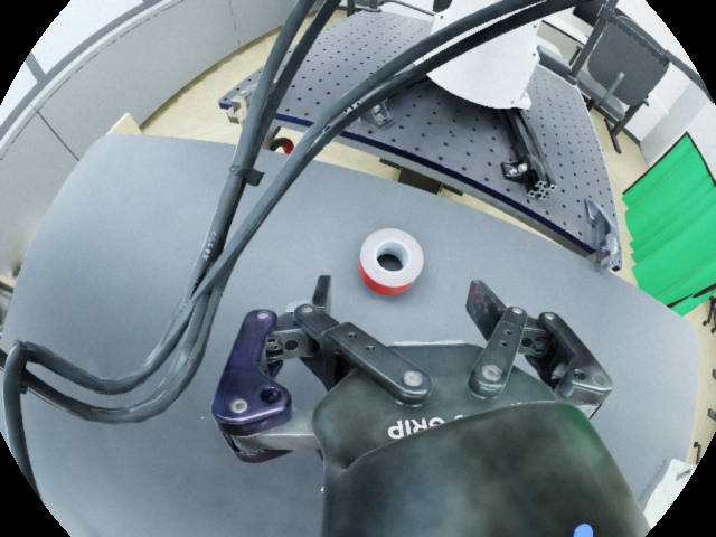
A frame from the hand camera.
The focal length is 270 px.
Along the optical axis, the surface at (314, 60) is offset behind the red tape roll near (408, 256) by 16 centimetres.
A straight line from the surface at (465, 246) to the surface at (119, 290) would be 37 centimetres long.
The red tape roll near (408, 256) and the surface at (319, 87) are 30 centimetres apart.
The camera sees the surface at (244, 426) at a depth of 6 centimetres.
